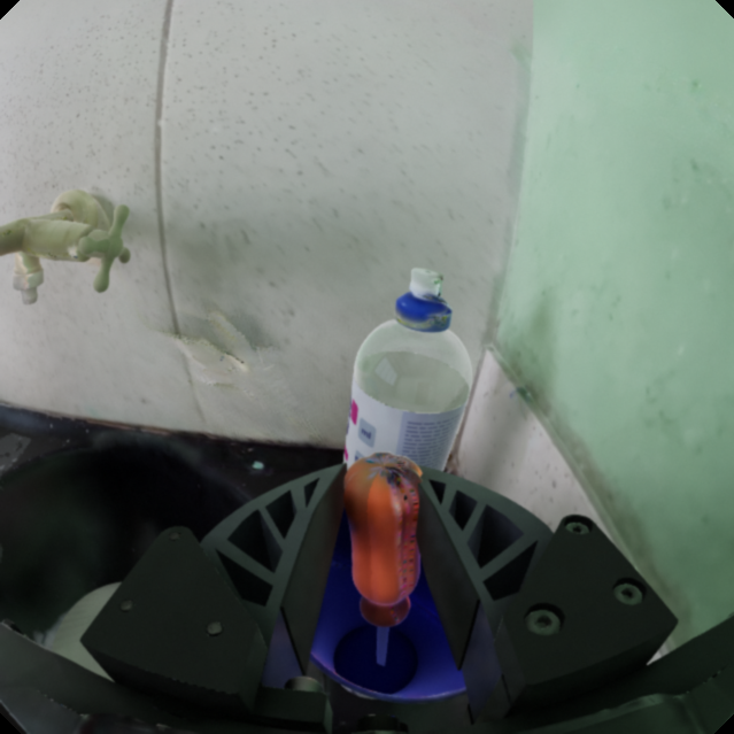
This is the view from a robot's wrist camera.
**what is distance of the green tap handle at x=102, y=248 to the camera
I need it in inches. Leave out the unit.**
6.4

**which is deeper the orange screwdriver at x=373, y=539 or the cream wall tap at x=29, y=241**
cream wall tap

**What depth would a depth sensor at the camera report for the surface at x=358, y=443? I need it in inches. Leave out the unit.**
7.4

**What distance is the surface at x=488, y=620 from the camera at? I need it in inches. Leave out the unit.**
1.6

